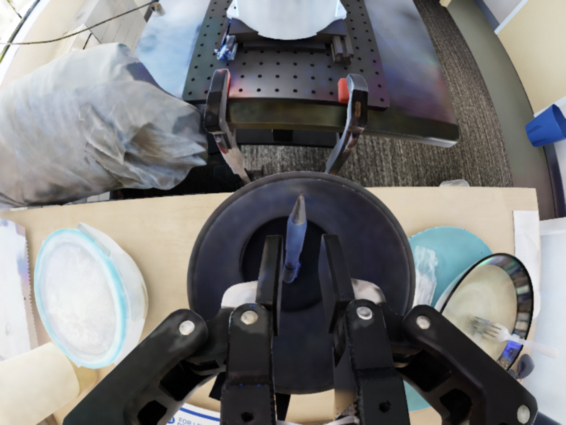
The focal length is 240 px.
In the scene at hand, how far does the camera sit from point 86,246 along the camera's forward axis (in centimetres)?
19.1

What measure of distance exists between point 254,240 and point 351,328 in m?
0.190

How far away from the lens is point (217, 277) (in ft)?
0.459

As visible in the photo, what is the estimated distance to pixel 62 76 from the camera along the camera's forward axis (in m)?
0.162

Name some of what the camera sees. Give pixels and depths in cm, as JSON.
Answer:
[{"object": "grey cloth", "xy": [97, 118], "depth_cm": 20.6}, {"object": "fork", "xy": [501, 335], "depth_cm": 20.5}, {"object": "blue lidded food container", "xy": [129, 274], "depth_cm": 22.1}, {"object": "blue pen", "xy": [290, 271], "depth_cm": 19.7}]

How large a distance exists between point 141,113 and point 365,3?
462 mm

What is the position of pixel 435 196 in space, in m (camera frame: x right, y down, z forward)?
(0.206, -0.021, 0.285)

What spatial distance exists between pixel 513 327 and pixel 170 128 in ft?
1.699

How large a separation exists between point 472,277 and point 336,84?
1.050 ft

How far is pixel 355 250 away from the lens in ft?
0.577

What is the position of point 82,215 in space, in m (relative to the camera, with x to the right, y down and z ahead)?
(-0.295, 0.004, 0.277)

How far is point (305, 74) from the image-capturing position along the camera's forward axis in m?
0.303

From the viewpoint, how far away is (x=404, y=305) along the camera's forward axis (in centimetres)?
10.1

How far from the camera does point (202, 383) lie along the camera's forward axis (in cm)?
6.6

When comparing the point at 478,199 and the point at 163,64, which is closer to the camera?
the point at 478,199

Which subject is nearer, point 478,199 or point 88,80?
point 88,80

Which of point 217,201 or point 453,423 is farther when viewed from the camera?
point 217,201

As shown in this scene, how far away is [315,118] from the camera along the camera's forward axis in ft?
1.009
